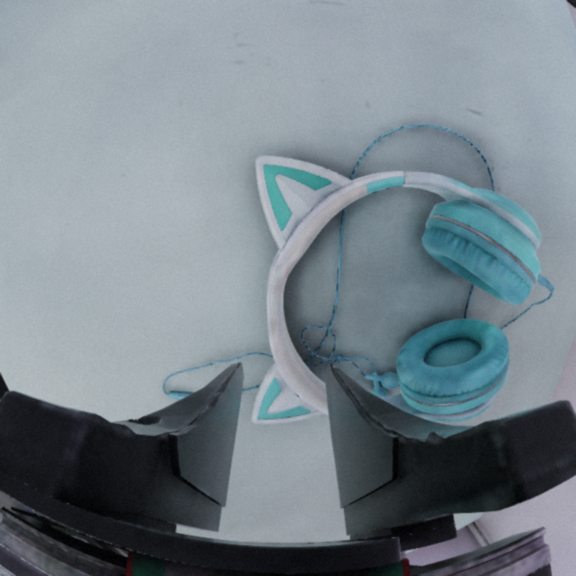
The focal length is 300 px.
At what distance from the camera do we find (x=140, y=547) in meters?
0.019

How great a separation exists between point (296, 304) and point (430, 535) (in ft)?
0.529

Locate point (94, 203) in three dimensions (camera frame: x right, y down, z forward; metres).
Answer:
(-0.123, -0.053, 0.157)

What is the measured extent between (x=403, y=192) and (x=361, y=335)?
0.358 feet

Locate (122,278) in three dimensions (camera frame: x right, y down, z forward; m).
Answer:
(-0.108, -0.006, 0.175)

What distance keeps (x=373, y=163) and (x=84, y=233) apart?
0.196m

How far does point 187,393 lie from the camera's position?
20.6 centimetres

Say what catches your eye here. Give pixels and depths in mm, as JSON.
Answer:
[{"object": "teal wired earphones", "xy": [391, 383], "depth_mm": 225}]

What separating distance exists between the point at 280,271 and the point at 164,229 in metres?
0.078

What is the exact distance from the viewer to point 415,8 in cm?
14.3

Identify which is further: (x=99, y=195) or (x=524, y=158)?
(x=524, y=158)

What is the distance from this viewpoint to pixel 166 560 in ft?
0.062

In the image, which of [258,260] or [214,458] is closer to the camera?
[214,458]

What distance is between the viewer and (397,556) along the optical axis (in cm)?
1.9

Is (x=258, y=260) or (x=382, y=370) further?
(x=382, y=370)

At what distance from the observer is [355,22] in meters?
0.145

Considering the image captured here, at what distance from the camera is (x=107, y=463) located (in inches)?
1.29

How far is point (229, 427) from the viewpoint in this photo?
11.1 cm
